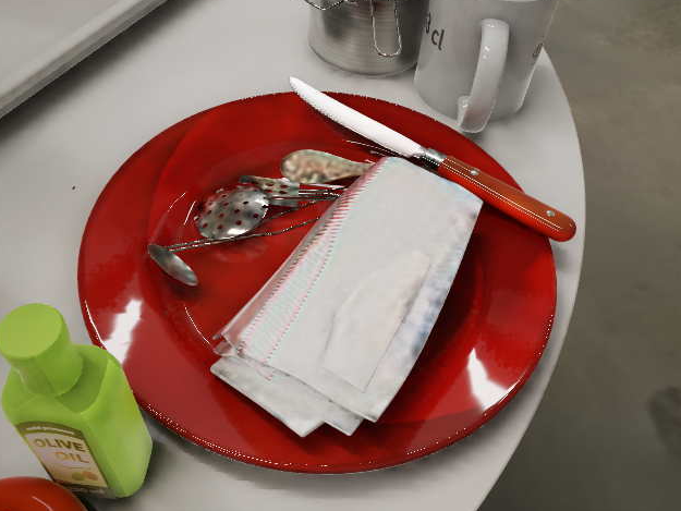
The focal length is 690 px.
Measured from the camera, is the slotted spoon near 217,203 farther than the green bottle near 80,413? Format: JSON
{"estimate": true}
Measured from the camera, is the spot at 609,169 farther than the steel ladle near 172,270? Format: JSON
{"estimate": true}
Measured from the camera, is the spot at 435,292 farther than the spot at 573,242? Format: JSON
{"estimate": false}
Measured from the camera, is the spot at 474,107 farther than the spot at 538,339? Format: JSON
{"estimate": true}
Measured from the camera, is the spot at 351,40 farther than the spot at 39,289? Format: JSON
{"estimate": true}
